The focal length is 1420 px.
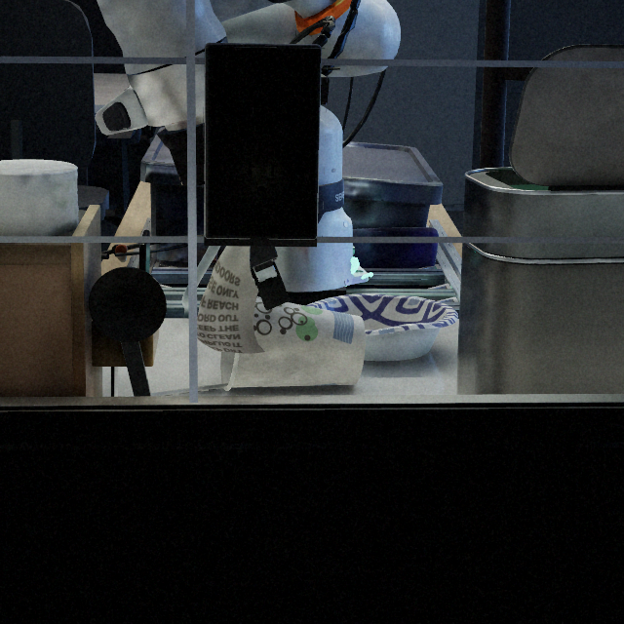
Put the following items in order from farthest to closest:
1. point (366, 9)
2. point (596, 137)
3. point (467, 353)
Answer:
point (366, 9) > point (467, 353) > point (596, 137)

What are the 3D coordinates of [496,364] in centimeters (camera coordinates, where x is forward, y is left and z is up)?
(100.0, -13.0, -3.7)

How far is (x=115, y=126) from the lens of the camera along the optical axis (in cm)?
118.5

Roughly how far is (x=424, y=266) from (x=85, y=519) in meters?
1.391

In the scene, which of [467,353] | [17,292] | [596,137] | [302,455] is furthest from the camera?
[467,353]

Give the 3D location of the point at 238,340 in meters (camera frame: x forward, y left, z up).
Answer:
(0.880, 0.046, -0.018)

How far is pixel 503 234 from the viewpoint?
0.978 metres

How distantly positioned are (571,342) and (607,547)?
20.6 cm

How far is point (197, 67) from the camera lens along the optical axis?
1.121m

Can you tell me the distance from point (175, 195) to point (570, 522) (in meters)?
1.382

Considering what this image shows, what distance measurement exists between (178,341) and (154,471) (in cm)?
59.1

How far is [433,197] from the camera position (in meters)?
2.120

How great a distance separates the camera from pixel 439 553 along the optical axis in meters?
0.816

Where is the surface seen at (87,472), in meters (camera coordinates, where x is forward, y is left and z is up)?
(0.792, 0.125, -0.089)

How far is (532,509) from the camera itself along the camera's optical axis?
0.813 meters

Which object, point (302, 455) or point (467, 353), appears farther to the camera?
point (467, 353)

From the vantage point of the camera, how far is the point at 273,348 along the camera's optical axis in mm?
1192

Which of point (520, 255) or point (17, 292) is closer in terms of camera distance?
point (17, 292)

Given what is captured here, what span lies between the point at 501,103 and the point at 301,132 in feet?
4.839

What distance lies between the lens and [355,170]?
223.4 cm

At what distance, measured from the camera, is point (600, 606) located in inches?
32.70

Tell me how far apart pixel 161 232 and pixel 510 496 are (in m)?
1.389

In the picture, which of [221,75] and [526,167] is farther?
[526,167]
